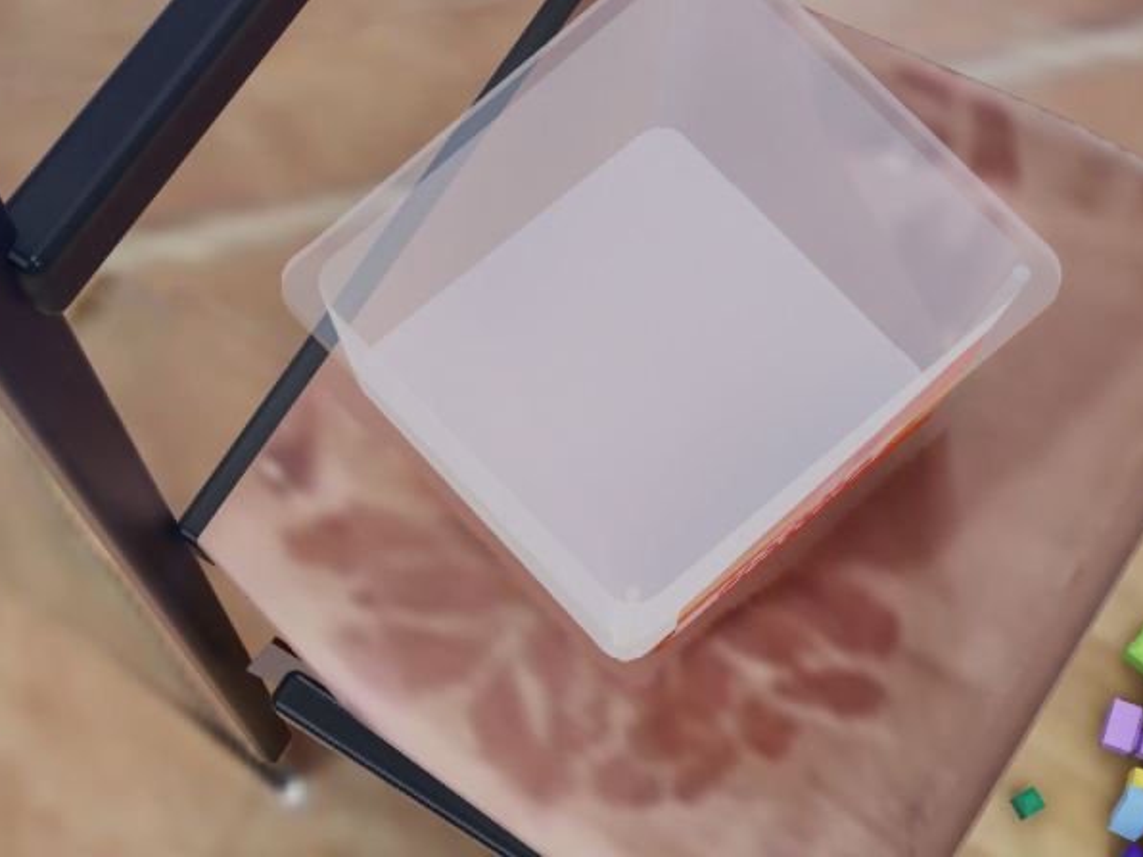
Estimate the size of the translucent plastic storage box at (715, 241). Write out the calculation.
True span ≈ 20.3 cm
Endpoints: (448, 484), (886, 88)
Span in the image = √((886 − 448)² + (484 − 88)²) = 590 px
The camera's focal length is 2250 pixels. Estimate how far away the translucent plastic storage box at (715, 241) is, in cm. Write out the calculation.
Distance from the camera = focal length × true span / span in the image = 2250 × 20.3 / 590 = 77.4 cm
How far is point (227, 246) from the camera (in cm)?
136.2
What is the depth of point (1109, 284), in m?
0.862
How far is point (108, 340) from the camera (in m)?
1.341
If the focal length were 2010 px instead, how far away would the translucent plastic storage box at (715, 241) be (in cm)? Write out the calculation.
Distance from the camera = focal length × true span / span in the image = 2010 × 20.3 / 590 = 69.2 cm
